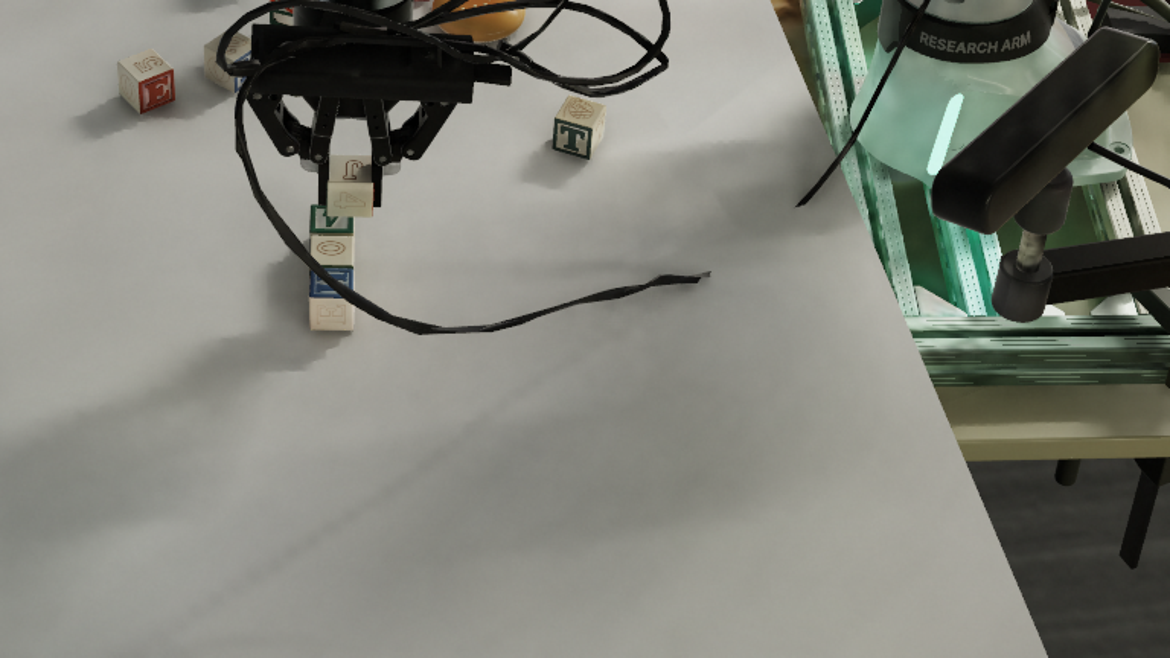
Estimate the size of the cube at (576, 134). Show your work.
Actual span ≈ 4.1 cm
Opposite edges: (571, 155), (586, 100)
Apparent span = √((586 - 571)² + (155 - 100)²) = 57 px
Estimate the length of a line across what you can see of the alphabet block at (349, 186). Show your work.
Actual span ≈ 4.0 cm
Opposite edges: (349, 216), (351, 155)
Apparent span = √((351 - 349)² + (216 - 155)²) = 61 px
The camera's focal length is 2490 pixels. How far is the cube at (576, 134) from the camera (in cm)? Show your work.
Depth = focal length × actual span / apparent span = 2490 × 4.1 / 57 = 179.1 cm
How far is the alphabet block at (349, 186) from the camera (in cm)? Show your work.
Depth = focal length × actual span / apparent span = 2490 × 4.0 / 61 = 163.3 cm
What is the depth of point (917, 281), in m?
1.930
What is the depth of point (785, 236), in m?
1.772
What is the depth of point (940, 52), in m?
1.877
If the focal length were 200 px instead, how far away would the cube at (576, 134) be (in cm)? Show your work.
Depth = focal length × actual span / apparent span = 200 × 4.1 / 57 = 14.4 cm
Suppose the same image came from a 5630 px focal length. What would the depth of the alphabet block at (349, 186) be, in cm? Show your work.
Depth = focal length × actual span / apparent span = 5630 × 4.0 / 61 = 369.2 cm
